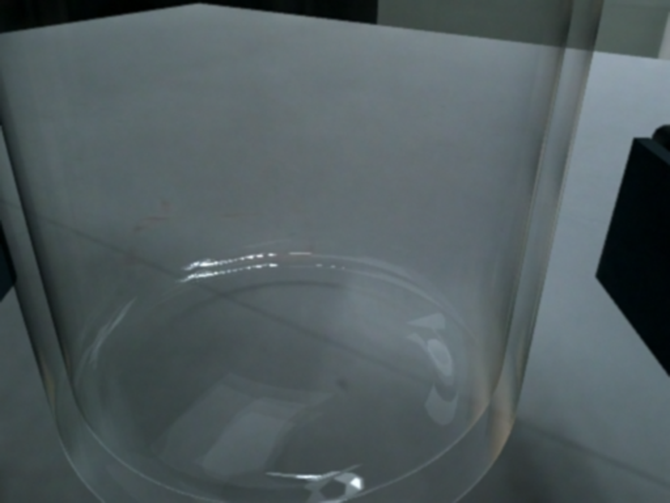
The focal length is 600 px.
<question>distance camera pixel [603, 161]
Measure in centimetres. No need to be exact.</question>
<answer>19cm</answer>
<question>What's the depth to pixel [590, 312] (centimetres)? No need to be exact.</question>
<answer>12cm</answer>
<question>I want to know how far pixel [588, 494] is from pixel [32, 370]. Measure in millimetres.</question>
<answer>91mm</answer>
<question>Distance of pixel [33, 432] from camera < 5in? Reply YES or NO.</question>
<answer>YES</answer>
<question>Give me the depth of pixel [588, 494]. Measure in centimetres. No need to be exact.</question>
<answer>8cm</answer>
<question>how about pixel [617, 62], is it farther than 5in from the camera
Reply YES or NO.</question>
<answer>YES</answer>
